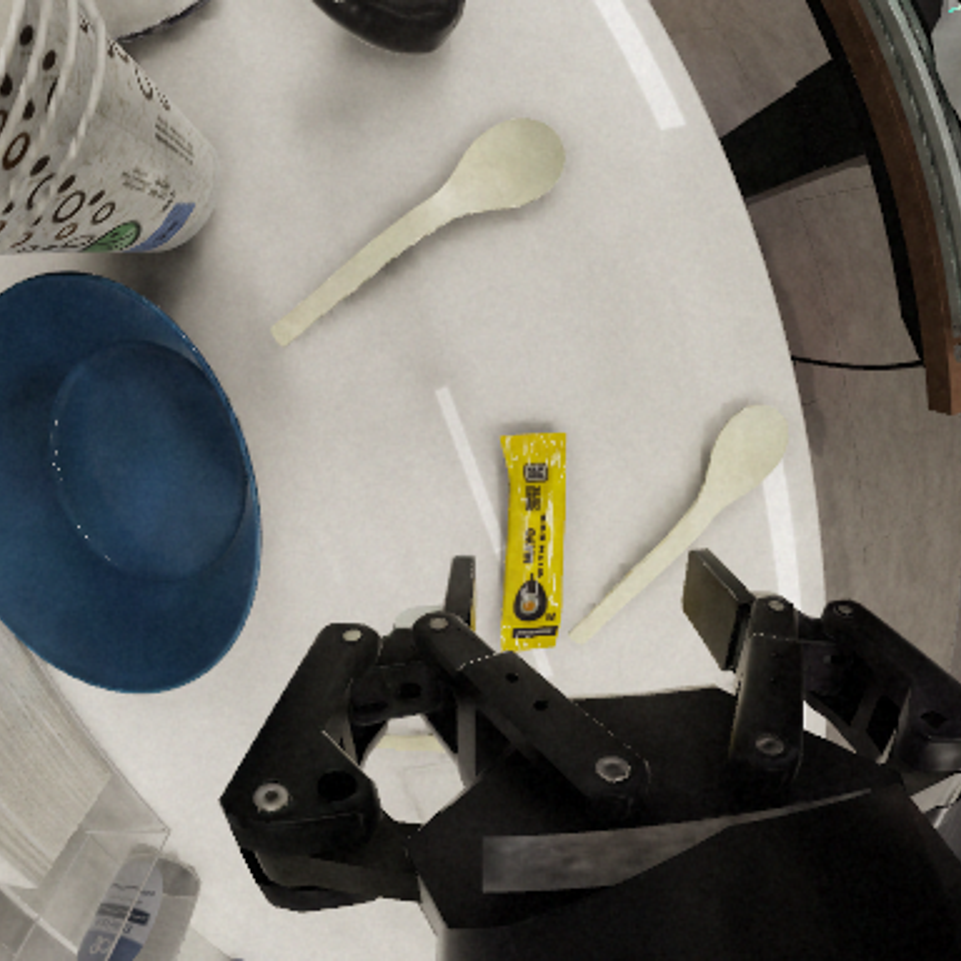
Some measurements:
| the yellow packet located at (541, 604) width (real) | 1 in |
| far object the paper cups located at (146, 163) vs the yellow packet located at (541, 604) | the yellow packet |
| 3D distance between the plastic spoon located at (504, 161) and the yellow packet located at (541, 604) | 8 in |
